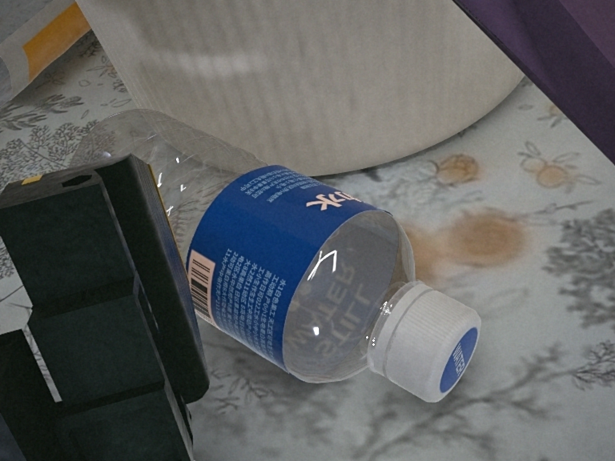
depth at pixel 284,243 ... 18.4 centimetres
how much farther pixel 410,89 is than pixel 42,404 ... 13.6 centimetres
camera range to pixel 148,306 ... 12.6 centimetres
measured distance pixel 281,98 to pixel 410,89 ... 5.1 centimetres
